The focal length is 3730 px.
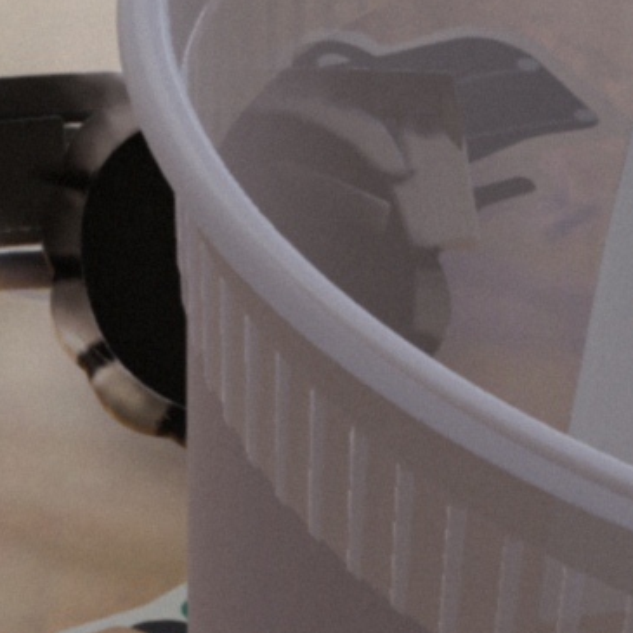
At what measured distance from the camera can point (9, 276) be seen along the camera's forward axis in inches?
17.10

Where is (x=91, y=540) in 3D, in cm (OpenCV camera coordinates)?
(-2.5, 2.5, 41.2)

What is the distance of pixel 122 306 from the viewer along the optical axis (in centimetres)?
41.6

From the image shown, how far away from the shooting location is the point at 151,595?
1.328 ft

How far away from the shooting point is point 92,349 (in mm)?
413

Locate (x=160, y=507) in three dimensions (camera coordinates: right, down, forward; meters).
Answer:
(-0.017, 0.021, 0.418)

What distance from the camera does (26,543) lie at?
0.410 meters

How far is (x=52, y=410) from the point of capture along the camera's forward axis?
431 millimetres

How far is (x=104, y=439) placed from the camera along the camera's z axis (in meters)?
0.428

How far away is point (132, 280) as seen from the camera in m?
0.418

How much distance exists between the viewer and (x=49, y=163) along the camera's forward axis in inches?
16.52

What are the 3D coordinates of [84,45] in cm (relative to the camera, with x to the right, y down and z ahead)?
(-3.1, -3.6, 50.0)
